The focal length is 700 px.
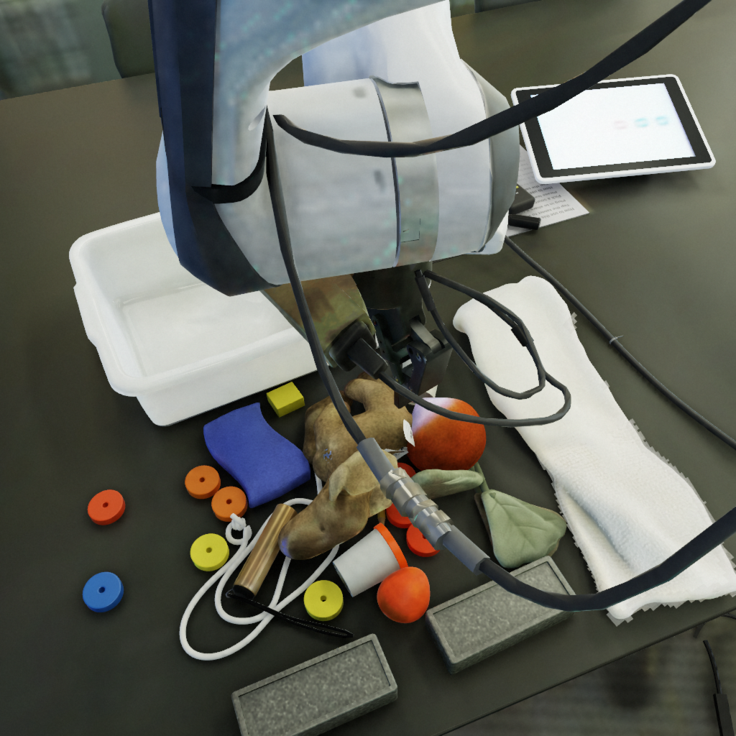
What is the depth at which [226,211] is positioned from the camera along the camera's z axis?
307 millimetres

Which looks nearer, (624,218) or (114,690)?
(114,690)

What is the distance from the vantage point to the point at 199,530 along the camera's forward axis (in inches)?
27.15

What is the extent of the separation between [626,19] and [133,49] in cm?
97.1

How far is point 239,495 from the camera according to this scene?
0.70 meters

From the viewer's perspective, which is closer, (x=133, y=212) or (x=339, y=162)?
(x=339, y=162)

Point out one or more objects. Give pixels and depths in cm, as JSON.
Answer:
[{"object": "rectangular block", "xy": [334, 679], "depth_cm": 56.9}, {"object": "black cable", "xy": [700, 419], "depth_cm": 74.9}, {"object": "tablet", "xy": [656, 129], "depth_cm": 104.6}, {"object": "white tapered container", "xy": [366, 573], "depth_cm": 61.9}]

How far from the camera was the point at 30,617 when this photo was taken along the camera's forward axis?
2.089ft

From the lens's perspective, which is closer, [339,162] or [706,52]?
[339,162]

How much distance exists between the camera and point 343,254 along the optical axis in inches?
13.57

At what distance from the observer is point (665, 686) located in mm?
1272

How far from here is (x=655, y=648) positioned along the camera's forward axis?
4.317 ft

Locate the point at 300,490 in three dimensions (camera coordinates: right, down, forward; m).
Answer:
(-0.069, 0.125, 0.717)

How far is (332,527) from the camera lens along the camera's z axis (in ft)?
2.09

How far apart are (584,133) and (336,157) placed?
2.744ft

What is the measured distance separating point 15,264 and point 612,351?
793 mm

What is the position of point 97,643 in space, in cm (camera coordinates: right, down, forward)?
(-23.8, 24.3, 61.9)

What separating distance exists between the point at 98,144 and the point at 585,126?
0.78 m
